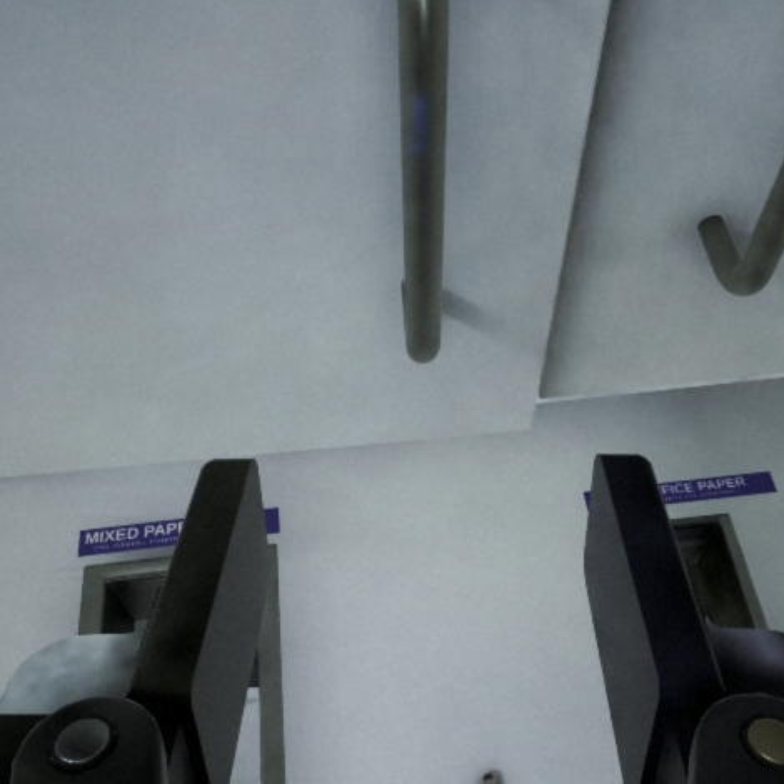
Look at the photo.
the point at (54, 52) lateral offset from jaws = left: 68 mm
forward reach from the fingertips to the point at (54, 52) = 76 mm
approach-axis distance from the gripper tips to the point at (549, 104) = 92 mm
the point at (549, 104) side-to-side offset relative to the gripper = right: 25 mm
